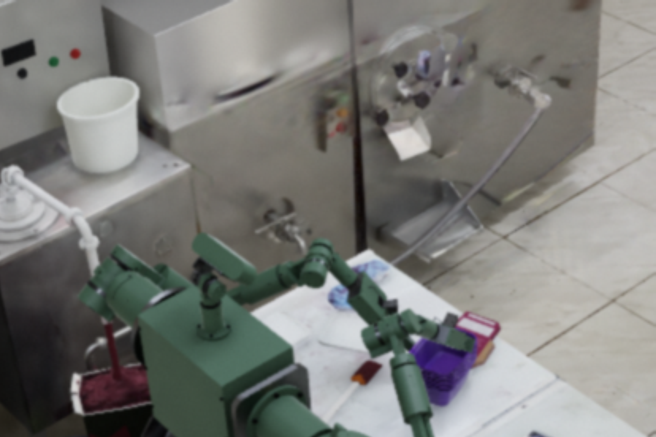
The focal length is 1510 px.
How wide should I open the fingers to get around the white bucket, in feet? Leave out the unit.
0.7
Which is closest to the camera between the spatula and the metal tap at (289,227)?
spatula
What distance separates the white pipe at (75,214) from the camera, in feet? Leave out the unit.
12.6
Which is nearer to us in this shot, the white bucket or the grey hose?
white bucket
